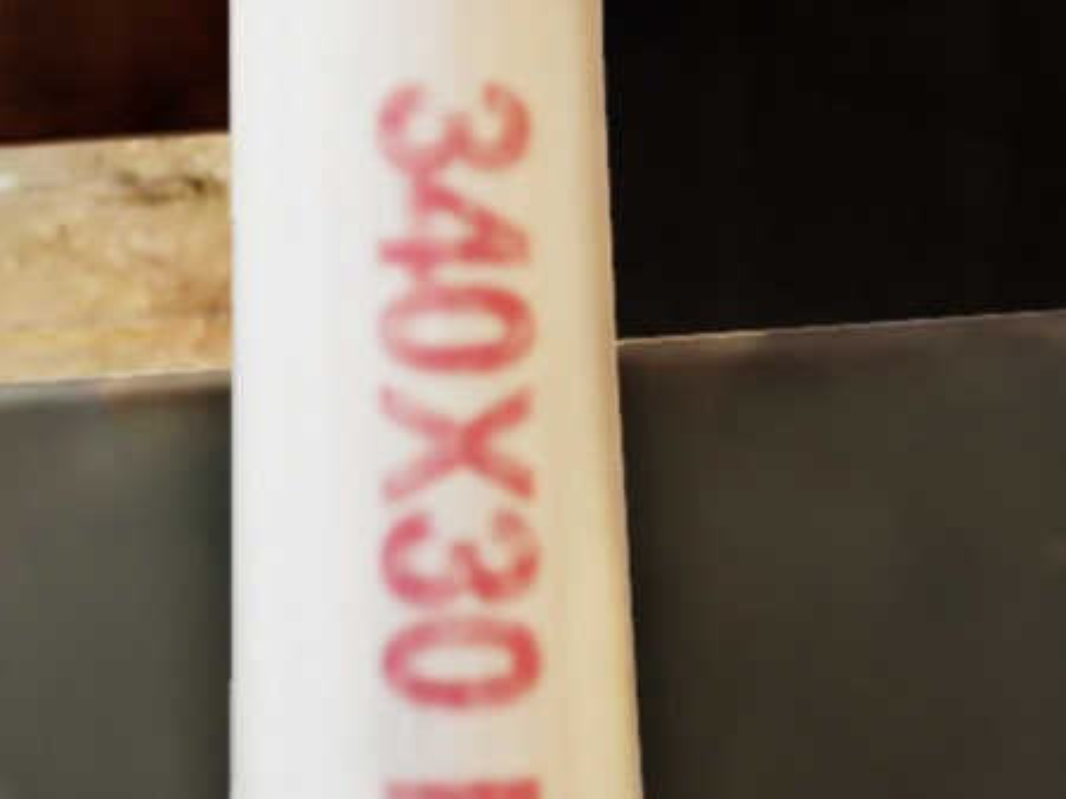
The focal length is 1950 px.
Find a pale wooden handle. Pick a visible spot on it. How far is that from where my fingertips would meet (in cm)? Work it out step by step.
Where the fingertips would meet: pixel (467, 655), depth ≈ 9.8 cm
Pale wooden handle: pixel (405, 490), depth ≈ 15.0 cm
Ahead = object depth − fingertip depth = 15.0 − 9.8 = 5.2 cm
Right of the fingertips ≈ -0.5 cm
Down from the fingertips ≈ 0.1 cm
Total distance = √(ahead² + right² + down²) = √(5.2² + (-0.5)² + 0.1²) = 5.2 cm
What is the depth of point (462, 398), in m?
0.151
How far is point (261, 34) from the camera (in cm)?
15.8
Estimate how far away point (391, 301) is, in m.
0.152
